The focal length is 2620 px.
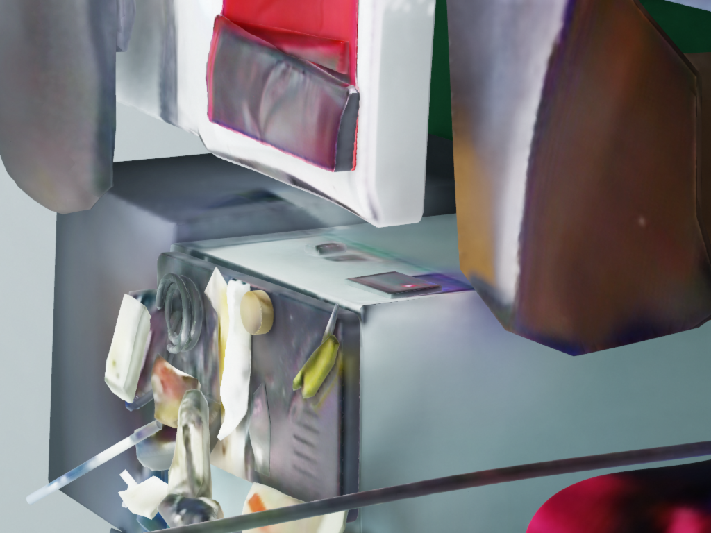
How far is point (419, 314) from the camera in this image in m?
3.465

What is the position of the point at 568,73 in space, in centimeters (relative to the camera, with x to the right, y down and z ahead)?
(26.7, -24.3, 329.7)

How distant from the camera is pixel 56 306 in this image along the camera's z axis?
166.25 inches

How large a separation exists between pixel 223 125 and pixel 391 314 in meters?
0.351

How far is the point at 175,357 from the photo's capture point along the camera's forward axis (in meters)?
3.800

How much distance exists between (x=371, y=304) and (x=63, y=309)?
918 mm

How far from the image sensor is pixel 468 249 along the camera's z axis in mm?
3476

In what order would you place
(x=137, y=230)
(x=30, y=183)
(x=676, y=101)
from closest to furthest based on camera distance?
(x=676, y=101), (x=30, y=183), (x=137, y=230)

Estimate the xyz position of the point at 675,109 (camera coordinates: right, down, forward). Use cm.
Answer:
(38.4, -18.8, 314.4)

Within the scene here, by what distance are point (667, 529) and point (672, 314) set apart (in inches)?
16.12

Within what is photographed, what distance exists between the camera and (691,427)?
374.5cm

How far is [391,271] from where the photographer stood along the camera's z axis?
3.593m

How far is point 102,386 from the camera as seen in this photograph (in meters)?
4.112

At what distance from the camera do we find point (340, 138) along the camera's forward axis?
328.4 cm

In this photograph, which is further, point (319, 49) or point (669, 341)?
point (669, 341)

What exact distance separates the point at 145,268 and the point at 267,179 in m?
0.288

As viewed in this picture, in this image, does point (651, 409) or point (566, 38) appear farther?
point (651, 409)

